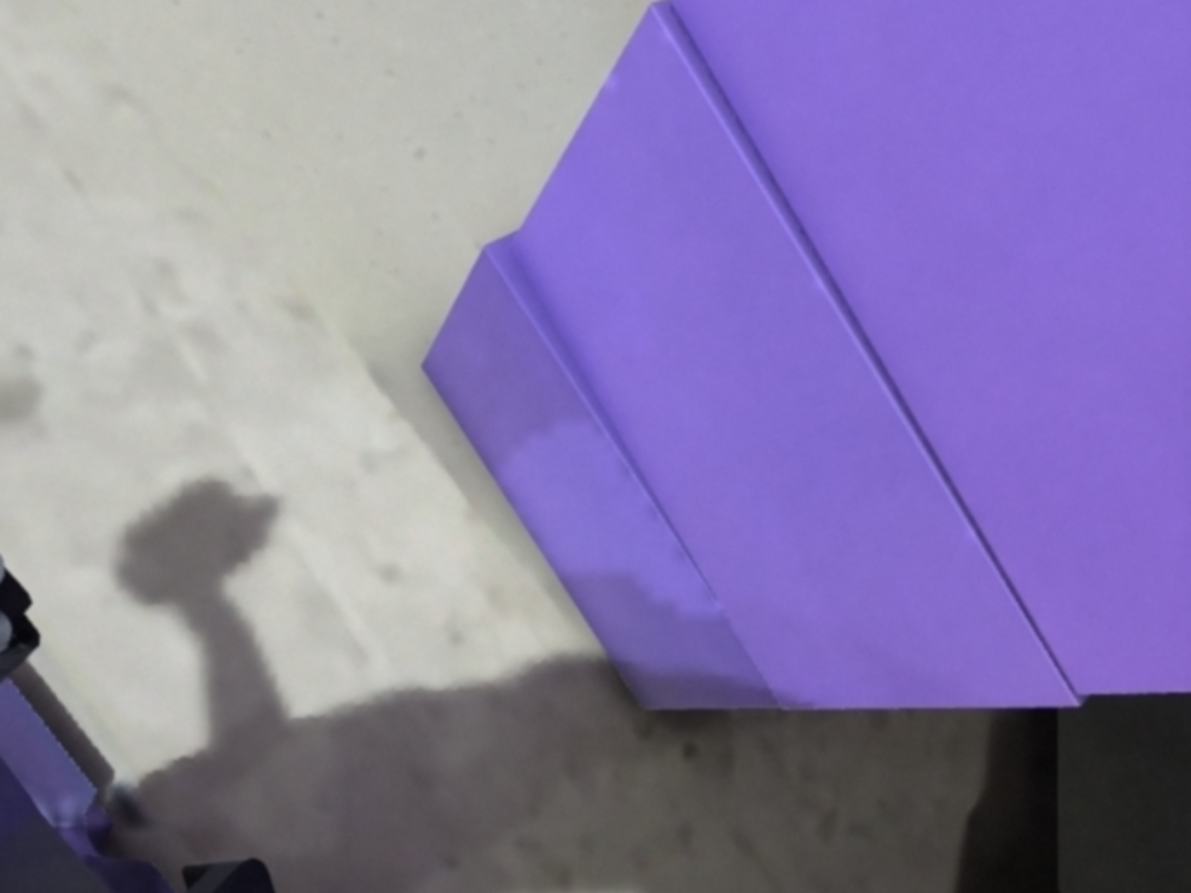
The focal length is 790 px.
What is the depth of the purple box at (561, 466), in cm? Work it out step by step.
True span ≈ 13.9 cm
Edges: (462, 287), (695, 707)
Apparent span = √((695 - 462)² + (707 - 287)²) = 480 px
Depth = focal length · true span / apparent span = 790 · 13.9 / 480 = 22.9 cm
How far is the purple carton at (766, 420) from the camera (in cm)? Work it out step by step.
True span ≈ 13.4 cm
Edges: (584, 118), (939, 707)
Apparent span = √((939 - 584)² + (707 - 118)²) = 688 px
Depth = focal length · true span / apparent span = 790 · 13.4 / 688 = 15.4 cm
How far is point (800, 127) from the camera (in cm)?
12.1
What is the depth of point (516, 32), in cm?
31.6
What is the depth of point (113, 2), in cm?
26.0
